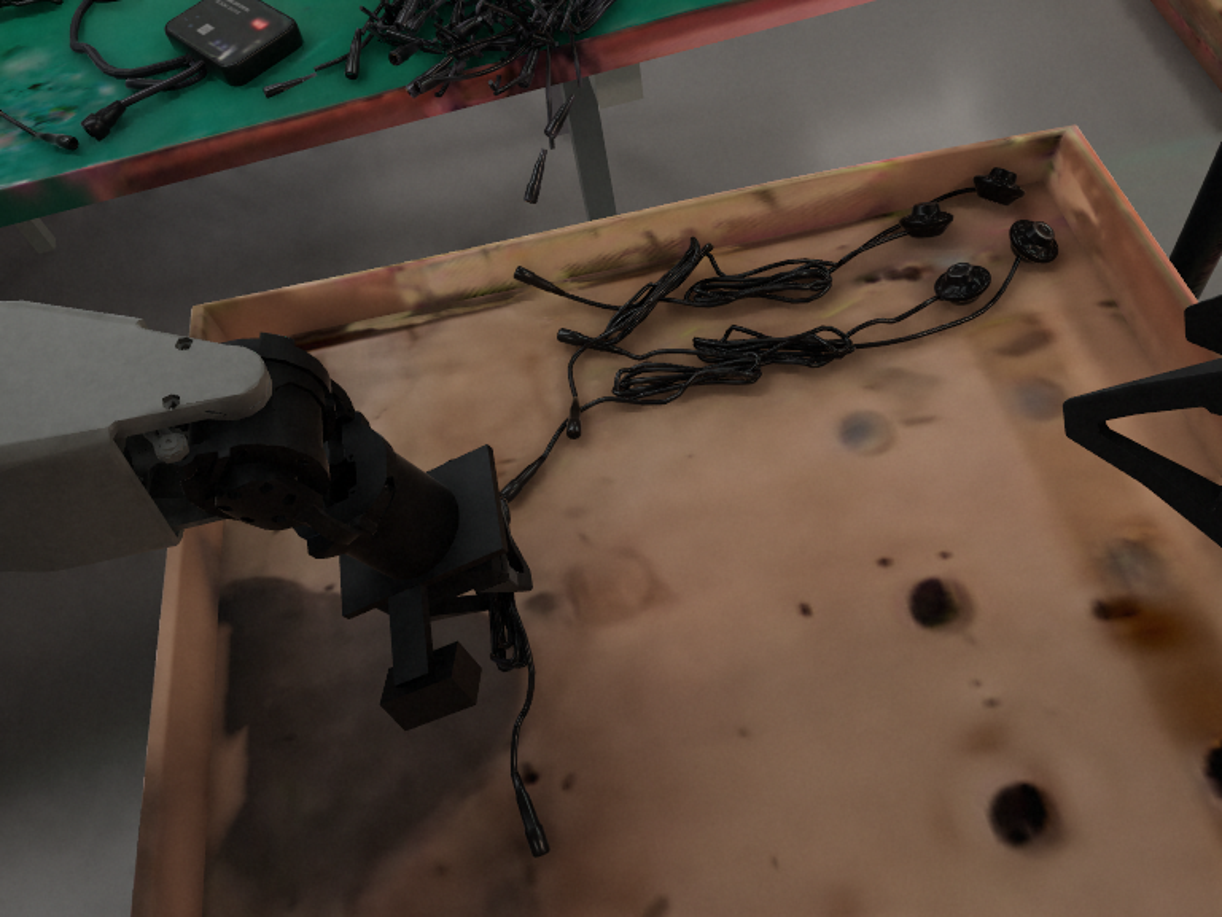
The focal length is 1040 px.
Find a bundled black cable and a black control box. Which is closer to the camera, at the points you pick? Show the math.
Bundled black cable: at (691, 376), depth ≈ 75.2 cm
Black control box: at (231, 45), depth ≈ 83.3 cm
Depths: 75.2 < 83.3
Answer: bundled black cable
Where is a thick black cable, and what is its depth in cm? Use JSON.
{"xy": [129, 74], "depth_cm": 85.4}
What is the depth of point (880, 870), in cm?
56.3
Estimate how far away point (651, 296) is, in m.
0.787
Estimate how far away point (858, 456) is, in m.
0.714
